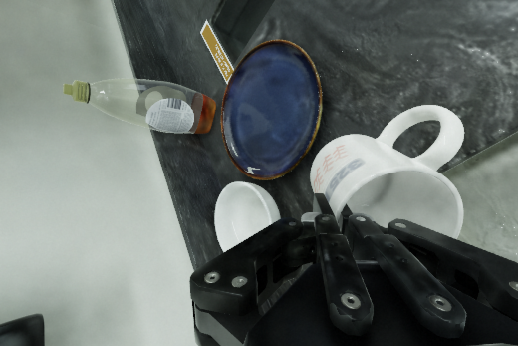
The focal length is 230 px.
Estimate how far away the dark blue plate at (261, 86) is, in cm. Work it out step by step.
Real size ≈ 21.8 cm
Edges: (271, 40), (271, 179)
Size in pixels = 179 - 40 = 139 px
Depth = focal length · real size / size in pixels = 230 · 21.8 / 139 = 36.1 cm
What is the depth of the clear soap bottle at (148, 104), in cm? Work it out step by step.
Real size ≈ 8.5 cm
Edges: (143, 126), (155, 79)
Size in pixels = √((155 - 143)² + (126 - 79)²) = 49 px
Depth = focal length · real size / size in pixels = 230 · 8.5 / 49 = 39.9 cm
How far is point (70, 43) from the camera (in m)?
0.463
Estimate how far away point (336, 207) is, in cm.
13.6
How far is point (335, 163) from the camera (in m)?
0.171
